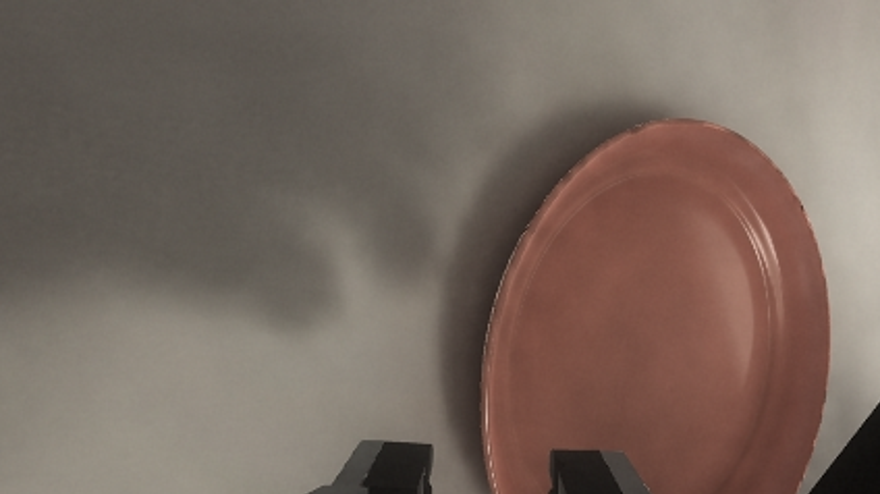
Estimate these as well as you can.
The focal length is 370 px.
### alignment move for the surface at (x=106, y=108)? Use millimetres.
98 mm to the left; 84 mm up

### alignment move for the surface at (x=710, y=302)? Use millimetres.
110 mm to the right; 20 mm up

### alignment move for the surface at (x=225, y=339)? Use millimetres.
76 mm to the left; 22 mm up

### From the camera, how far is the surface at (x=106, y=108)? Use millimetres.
96 mm

